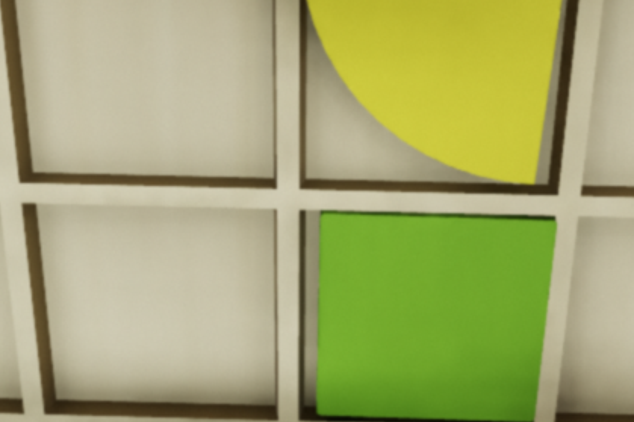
Prompt: I'm curious how wide the green square tile seen at <450, 289> is. Answer in a sentence.
Response: I'd estimate 2.5 cm.

